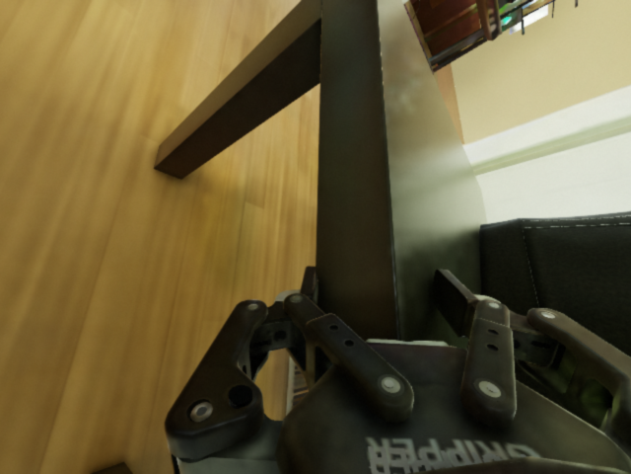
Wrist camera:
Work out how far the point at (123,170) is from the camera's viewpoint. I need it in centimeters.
42.3

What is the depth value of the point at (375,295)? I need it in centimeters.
12.1

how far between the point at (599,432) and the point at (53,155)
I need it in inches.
22.0

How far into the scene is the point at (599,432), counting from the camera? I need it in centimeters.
6.2

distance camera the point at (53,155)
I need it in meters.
0.360

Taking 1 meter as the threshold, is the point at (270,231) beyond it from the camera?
No.

